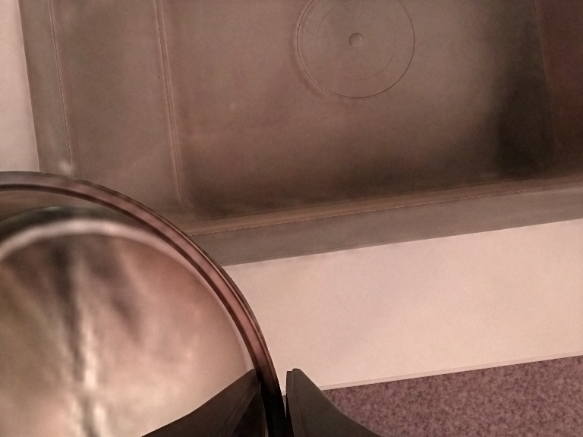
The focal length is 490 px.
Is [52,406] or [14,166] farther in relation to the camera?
[14,166]

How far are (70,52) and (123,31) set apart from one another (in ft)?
0.129

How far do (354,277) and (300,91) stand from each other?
10.7cm

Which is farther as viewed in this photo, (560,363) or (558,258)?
(560,363)

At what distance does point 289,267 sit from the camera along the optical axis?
17.5cm

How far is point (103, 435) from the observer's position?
0.114m

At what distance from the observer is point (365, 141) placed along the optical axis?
240 mm

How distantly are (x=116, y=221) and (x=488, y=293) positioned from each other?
0.421 feet

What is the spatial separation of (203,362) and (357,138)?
0.509 feet

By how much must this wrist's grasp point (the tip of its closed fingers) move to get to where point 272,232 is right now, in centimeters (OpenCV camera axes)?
(-0.3, -2.9, 7.0)

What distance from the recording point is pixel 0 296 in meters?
0.117

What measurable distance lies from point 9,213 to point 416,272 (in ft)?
0.416

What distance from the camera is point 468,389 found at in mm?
811

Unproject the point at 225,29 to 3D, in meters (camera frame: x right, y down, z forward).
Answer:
(-0.032, -0.092, 0.241)

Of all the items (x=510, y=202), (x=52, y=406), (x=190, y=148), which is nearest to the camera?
(x=52, y=406)

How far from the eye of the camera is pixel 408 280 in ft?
0.573

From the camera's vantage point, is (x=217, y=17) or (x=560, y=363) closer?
(x=217, y=17)

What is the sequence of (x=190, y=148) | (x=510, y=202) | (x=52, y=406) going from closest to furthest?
(x=52, y=406) → (x=510, y=202) → (x=190, y=148)

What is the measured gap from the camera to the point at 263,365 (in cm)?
8.3

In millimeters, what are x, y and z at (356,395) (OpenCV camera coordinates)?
(106, 290, 810)

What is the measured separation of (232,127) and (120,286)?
0.456 feet

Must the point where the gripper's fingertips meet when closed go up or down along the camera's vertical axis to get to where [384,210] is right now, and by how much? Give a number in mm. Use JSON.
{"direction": "up", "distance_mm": 36}

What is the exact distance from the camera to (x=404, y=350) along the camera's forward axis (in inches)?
6.86

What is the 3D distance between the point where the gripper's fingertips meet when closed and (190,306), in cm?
2.8

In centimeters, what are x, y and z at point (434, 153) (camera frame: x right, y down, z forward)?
(6.9, -3.1, 24.0)

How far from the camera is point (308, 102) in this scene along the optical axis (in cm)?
24.0

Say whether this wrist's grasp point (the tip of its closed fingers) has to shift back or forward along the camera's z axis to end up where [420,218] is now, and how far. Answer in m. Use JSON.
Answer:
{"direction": "forward", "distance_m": 0.070}
